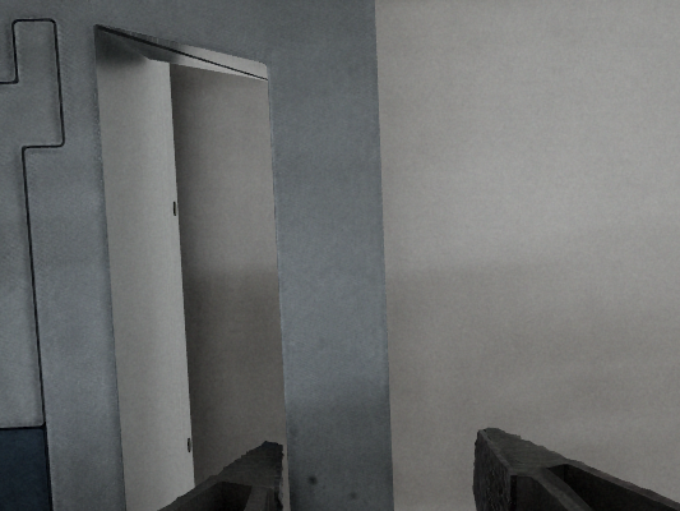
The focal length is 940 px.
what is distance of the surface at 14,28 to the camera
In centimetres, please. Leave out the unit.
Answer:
12.2
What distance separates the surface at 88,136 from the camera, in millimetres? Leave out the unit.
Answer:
124
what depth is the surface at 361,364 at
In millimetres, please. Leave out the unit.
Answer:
128
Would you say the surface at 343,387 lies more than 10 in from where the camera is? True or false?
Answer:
False
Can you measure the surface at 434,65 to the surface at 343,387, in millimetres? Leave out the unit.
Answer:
103
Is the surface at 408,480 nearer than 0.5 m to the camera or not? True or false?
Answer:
True
